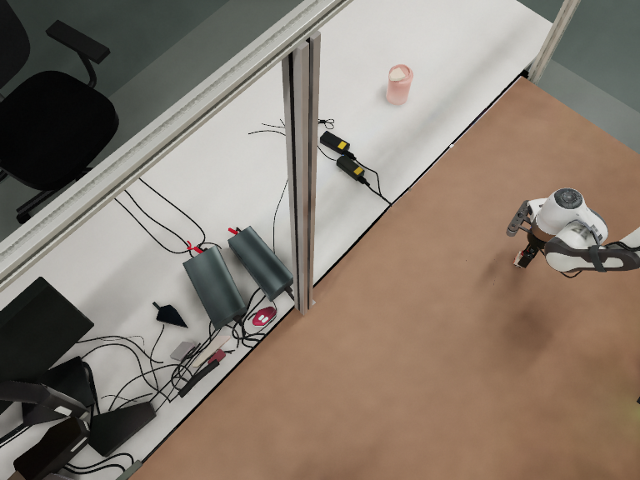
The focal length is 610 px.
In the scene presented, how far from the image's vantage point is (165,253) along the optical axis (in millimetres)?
1974

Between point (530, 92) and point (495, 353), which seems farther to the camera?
point (530, 92)

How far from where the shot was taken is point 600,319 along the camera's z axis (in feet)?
6.237

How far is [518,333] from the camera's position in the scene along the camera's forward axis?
1880 millimetres

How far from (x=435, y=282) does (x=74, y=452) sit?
3.817 ft

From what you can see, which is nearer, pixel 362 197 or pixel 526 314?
pixel 526 314

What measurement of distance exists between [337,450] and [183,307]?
62.9cm

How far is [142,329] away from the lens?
187.0cm

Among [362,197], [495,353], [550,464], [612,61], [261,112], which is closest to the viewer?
[550,464]

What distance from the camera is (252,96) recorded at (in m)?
2.234

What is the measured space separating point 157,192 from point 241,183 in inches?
11.00

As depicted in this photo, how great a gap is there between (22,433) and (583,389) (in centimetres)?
162.8

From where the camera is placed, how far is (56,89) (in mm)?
2526

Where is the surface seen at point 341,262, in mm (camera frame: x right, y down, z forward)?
(68, 71, 1968)

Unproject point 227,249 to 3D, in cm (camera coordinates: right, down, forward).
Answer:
(-30.0, 3.1, 198.3)

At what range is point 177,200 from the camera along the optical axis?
2.054 metres

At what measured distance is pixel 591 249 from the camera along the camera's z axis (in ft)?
4.892
